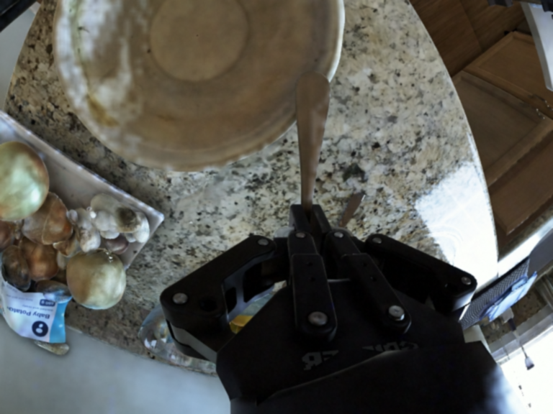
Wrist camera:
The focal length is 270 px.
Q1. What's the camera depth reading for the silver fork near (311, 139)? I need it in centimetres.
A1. About 14.8 cm from the camera.

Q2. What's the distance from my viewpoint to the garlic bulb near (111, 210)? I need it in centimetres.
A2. The depth is 26.1 cm.

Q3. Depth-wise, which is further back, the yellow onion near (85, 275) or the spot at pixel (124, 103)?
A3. The yellow onion near (85, 275) is the more distant one.

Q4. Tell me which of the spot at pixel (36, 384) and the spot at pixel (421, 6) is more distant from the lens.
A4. My answer is the spot at pixel (421, 6).

